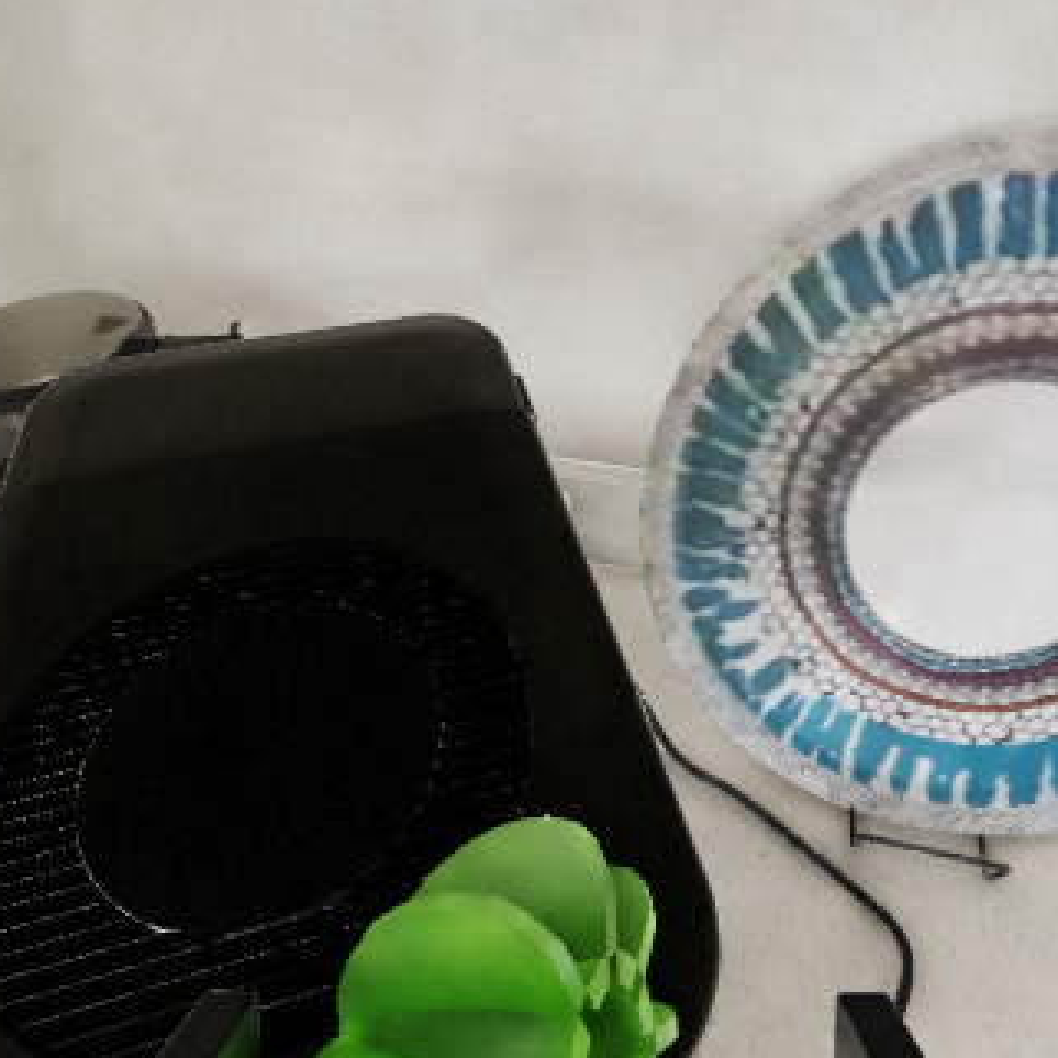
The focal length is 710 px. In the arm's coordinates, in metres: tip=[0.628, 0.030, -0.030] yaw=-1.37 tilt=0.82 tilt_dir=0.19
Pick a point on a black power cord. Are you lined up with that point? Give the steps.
Black power cord: pixel (901, 937)
Spot straight below the gripper: (553, 1004)
Error right in the image ≈ 0.193 m
Error up in the image ≈ 0.087 m
Image right, in the arm's axes = (cos(yaw), sin(yaw)) = (cos(-1.37), sin(-1.37)) = (0.199, -0.980)
Image up, in the arm's axes = (-sin(yaw), cos(yaw)) = (0.980, 0.199)
Move = error right × image right + error up × image up = 0.193 × (0.199, -0.980) + 0.087 × (0.980, 0.199) = (0.124, -0.172) m
Goal = tip + move = (0.628, 0.030) + (0.124, -0.172) = (0.752, -0.142) m
Length of the move = √(0.124² + (-0.172)²) = 0.212 m
Lined up (within 0.02 m)? 0.212 ≥ 0.02, so no
